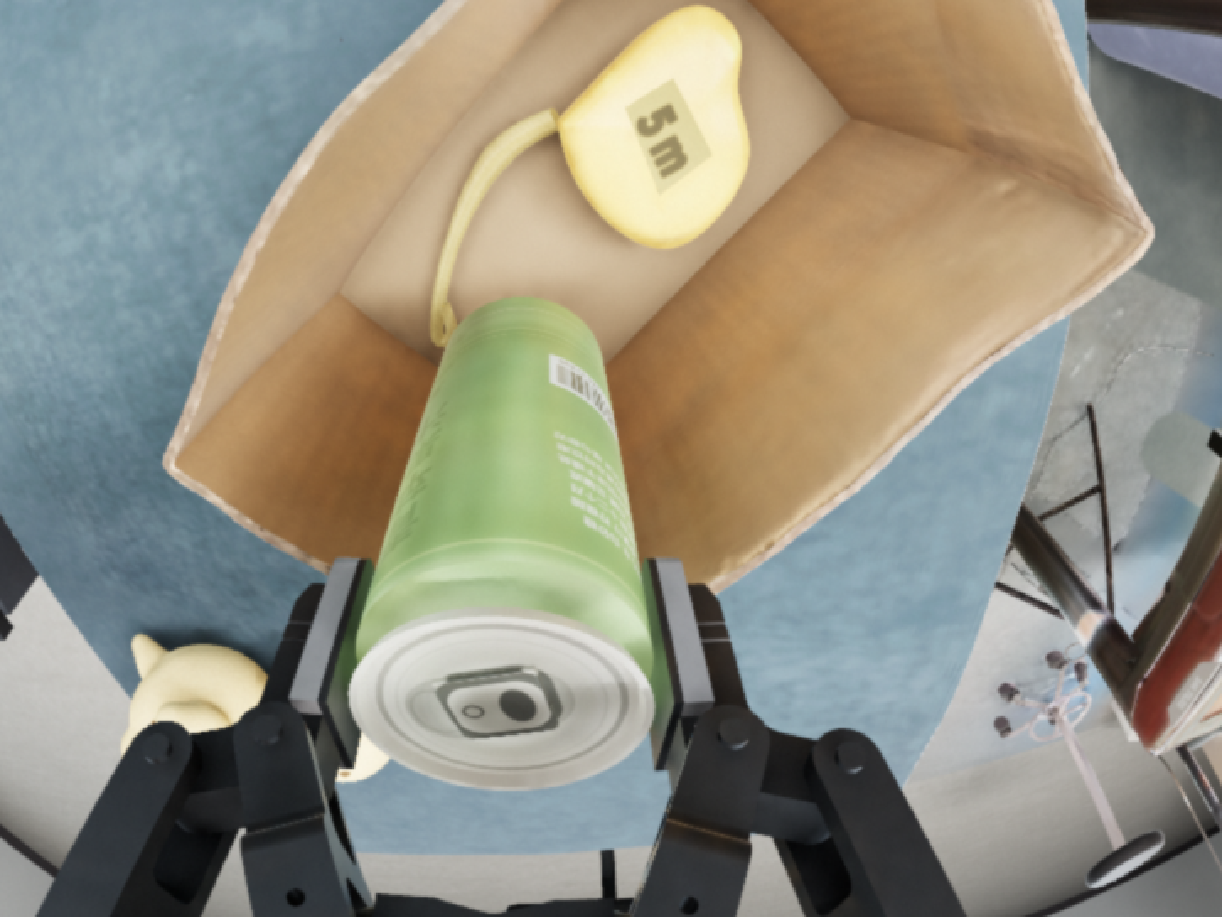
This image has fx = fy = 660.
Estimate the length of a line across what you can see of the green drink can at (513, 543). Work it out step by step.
Actual size ≈ 4.8 cm
Edges: (382, 543), (635, 543)
Size in the image = 635 - 382 = 253 px
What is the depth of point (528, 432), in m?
0.134
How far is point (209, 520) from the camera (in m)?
0.373
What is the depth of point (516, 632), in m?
0.099
